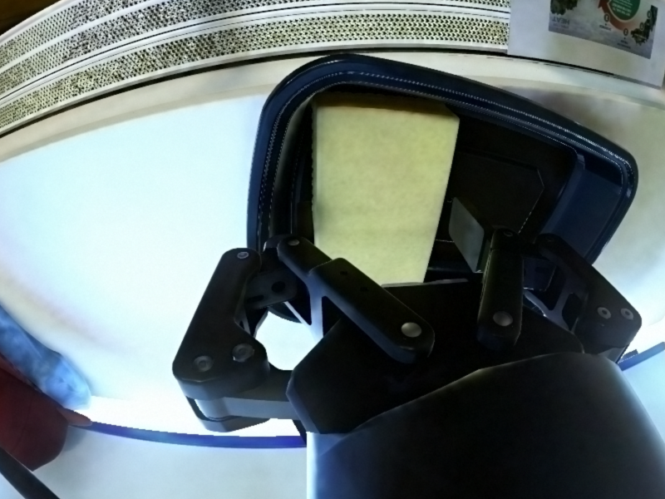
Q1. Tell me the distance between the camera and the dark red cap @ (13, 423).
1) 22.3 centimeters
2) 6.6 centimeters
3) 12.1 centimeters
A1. 1)

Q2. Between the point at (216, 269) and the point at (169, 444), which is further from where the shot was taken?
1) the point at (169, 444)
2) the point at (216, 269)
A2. 1)

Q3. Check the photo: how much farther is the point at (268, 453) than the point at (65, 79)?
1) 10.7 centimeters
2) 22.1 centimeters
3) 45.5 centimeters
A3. 1)

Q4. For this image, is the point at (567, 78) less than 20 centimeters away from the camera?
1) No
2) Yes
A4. 1)

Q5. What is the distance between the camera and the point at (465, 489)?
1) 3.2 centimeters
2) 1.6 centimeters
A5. 1)

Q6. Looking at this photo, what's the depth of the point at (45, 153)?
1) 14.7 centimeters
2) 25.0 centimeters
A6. 1)

